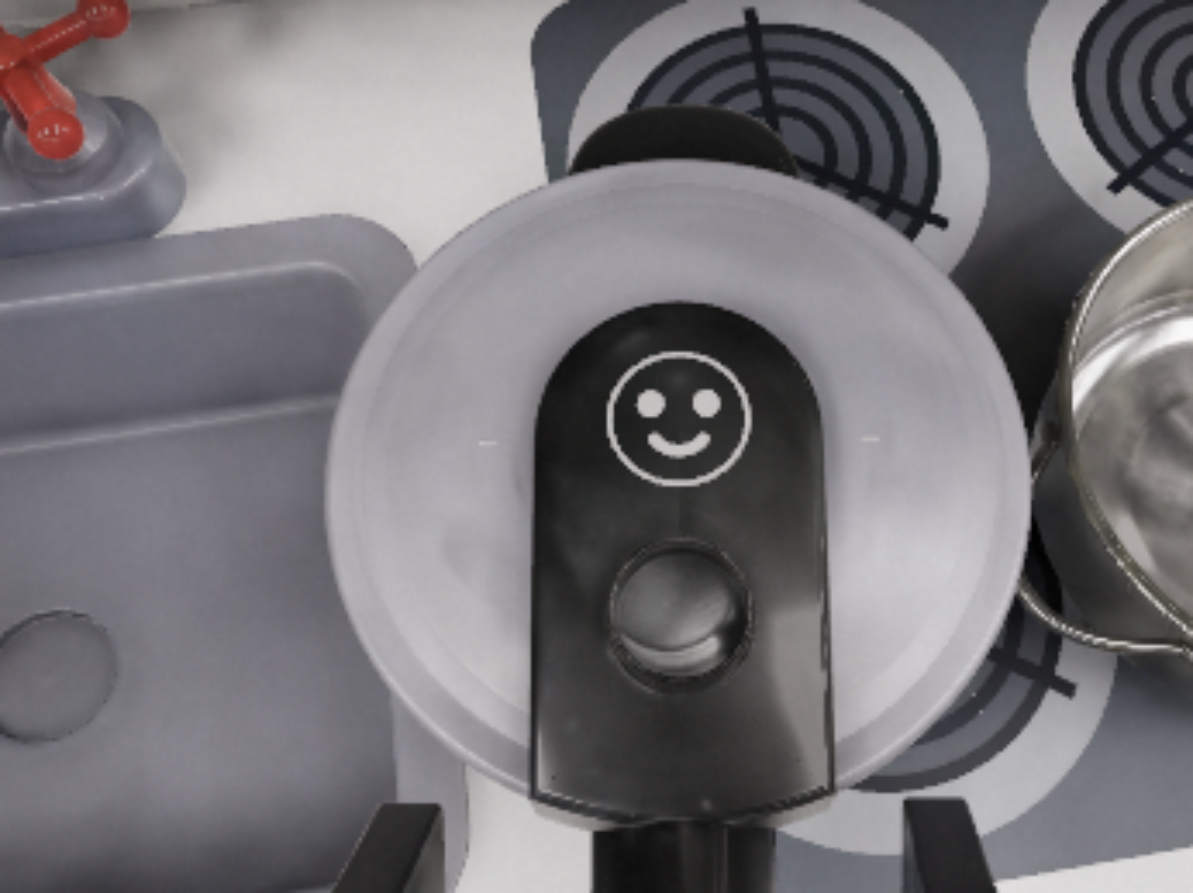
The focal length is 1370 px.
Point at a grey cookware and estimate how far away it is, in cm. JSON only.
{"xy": [736, 405], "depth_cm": 23.8}
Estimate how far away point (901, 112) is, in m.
0.390
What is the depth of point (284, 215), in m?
0.373
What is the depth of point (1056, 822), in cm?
31.2
